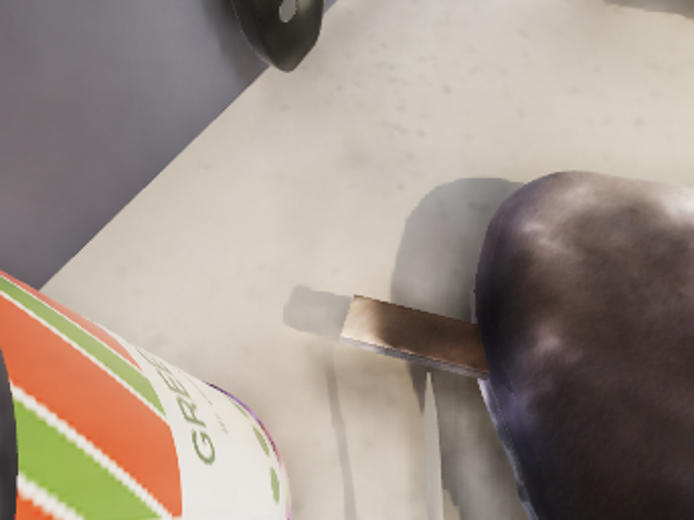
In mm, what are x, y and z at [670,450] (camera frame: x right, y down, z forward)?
(67, 39, 104)

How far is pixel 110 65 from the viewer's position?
15.3 cm

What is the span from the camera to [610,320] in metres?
0.117

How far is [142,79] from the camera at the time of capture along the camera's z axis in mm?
164

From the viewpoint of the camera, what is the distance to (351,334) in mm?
136

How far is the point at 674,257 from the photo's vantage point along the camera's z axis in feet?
0.397

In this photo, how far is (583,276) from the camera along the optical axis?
0.404 feet

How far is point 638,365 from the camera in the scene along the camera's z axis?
0.363ft

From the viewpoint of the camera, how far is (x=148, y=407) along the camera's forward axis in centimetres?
7.6

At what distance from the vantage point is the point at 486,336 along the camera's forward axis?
13.0cm

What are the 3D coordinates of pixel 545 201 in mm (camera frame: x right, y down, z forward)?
(51, -14, 135)

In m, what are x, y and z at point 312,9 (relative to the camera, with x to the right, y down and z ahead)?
(-0.008, -0.071, 0.165)
